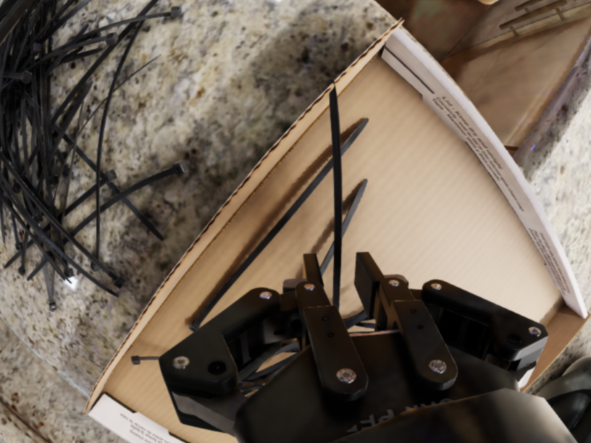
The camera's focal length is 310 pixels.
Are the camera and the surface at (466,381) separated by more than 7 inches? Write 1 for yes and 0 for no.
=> 0
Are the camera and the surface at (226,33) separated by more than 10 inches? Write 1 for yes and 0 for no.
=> 0
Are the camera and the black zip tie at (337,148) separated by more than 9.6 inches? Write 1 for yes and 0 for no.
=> 0
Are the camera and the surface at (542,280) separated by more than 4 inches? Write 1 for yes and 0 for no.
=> 1
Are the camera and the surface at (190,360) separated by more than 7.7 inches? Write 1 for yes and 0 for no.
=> 0
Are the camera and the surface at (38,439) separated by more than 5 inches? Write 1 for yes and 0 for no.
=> 1
